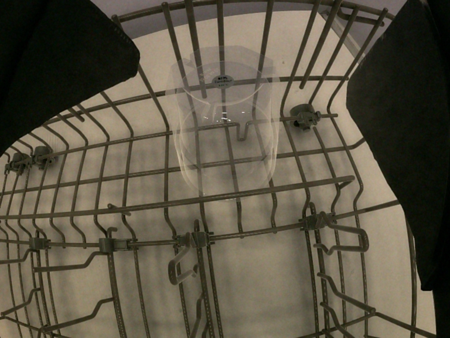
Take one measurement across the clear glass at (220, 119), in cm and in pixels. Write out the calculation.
Physical size ≈ 6.4 cm
Opposite edges: (171, 126), (280, 111)
Size in the image = √((280 − 171)² + (126 − 111)²) = 110 px
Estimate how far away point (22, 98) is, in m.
0.042
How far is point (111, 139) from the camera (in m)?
0.255
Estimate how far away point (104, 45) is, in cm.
6.5
